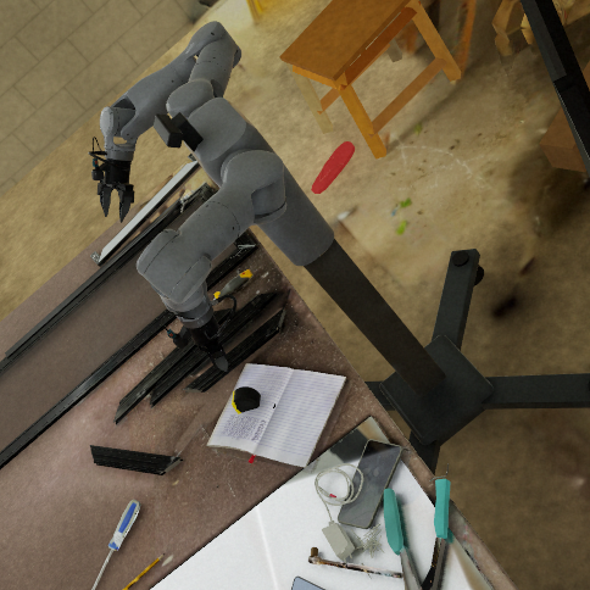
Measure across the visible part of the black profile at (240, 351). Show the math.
Real size ≈ 28.1 cm
Edge pixels: (192, 392), (283, 317)
Size in pixels = √((283 - 192)² + (392 - 317)²) = 118 px
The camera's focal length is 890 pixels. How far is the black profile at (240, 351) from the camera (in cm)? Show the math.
Distance = focal length × real size / size in pixels = 890 × 28.1 / 118 = 211.9 cm
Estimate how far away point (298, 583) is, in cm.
164.6
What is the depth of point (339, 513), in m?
1.685
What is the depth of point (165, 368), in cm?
221.2
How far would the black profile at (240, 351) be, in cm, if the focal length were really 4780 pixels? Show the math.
Distance = focal length × real size / size in pixels = 4780 × 28.1 / 118 = 1138.3 cm
